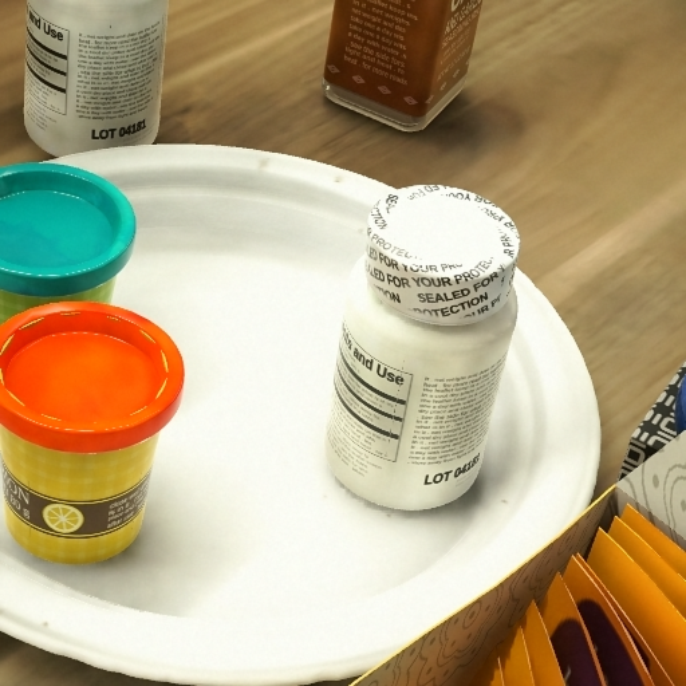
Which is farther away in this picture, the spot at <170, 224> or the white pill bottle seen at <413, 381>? spot at <170, 224>
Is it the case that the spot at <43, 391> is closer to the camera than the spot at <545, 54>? yep
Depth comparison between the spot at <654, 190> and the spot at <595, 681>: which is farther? spot at <654, 190>
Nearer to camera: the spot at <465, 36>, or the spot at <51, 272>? spot at <51, 272>
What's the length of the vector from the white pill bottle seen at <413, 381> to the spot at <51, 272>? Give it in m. 0.100
